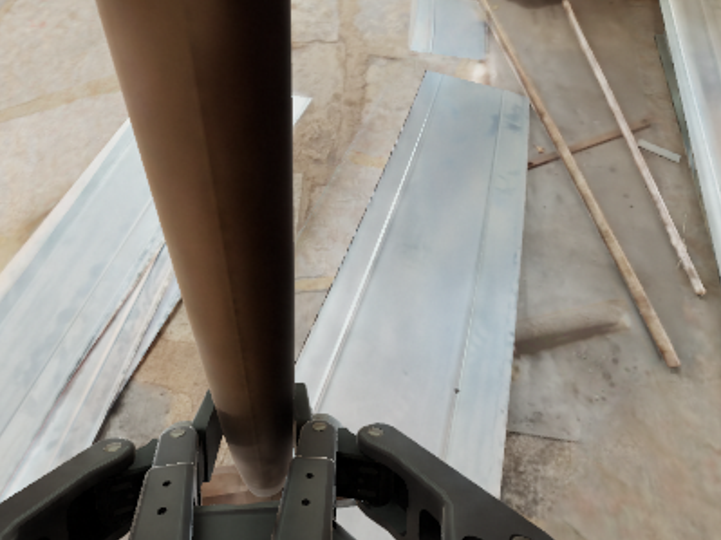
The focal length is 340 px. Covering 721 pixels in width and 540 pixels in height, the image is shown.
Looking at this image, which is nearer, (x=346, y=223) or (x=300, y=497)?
(x=300, y=497)

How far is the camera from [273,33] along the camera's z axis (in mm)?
64

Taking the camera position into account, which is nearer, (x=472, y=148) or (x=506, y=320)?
(x=506, y=320)

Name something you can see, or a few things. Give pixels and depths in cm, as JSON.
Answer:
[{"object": "long thin brown rod", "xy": [584, 195], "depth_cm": 83.3}]

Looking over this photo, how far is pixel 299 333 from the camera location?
0.656 m

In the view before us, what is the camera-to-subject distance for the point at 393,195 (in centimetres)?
64.4

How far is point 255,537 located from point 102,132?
3.672ft

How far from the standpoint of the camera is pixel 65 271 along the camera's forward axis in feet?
2.122

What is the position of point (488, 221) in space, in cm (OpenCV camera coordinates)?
(20.2, -7.6, 63.8)

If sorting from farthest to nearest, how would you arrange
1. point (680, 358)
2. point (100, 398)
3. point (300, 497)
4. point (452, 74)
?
point (452, 74) → point (680, 358) → point (100, 398) → point (300, 497)

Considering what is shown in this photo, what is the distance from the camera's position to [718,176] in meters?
0.787

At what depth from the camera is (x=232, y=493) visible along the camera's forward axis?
173 millimetres

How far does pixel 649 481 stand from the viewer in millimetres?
609

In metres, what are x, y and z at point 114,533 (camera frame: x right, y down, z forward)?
(-0.074, 0.079, 0.084)

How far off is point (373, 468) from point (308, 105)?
96.8cm

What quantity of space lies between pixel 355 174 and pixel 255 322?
2.550 ft

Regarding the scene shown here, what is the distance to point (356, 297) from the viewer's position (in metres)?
0.492

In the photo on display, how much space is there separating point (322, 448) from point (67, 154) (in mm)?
1104
